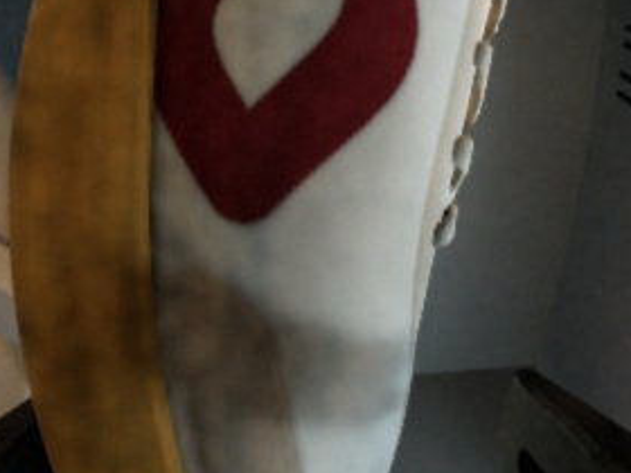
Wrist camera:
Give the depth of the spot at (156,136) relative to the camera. 62 mm.
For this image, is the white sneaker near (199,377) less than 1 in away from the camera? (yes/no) No
